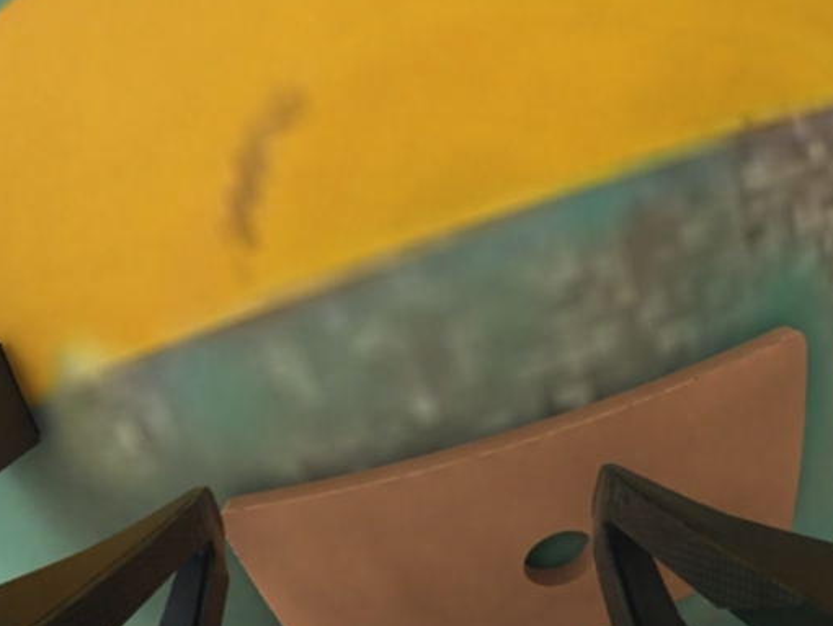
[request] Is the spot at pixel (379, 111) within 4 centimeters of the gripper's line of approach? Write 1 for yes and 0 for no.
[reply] 0
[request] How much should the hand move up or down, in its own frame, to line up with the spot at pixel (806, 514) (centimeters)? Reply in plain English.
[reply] In the gripper's frame, the vertical correction needed to align with the spot at pixel (806, 514) is 7.1 centimeters down.
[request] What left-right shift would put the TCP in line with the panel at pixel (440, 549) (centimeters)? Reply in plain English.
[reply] Laterally, the panel at pixel (440, 549) lies away from the gripper tips by 1.2 centimeters to the right.
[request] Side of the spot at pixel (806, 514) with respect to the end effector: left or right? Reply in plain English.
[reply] Measured against the claw, the spot at pixel (806, 514) lies right.
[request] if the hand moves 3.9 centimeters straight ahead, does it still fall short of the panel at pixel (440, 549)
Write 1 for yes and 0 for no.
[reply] 0
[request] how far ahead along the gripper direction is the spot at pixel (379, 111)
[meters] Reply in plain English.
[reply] The along-axis distance from the fingertips to the spot at pixel (379, 111) works out to 0.057 meters.
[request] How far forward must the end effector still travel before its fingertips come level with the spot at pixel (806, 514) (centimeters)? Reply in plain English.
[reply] Ignoring sideways offset, the spot at pixel (806, 514) is ahead of the fingertips along the approach axis by 2.7 centimeters.
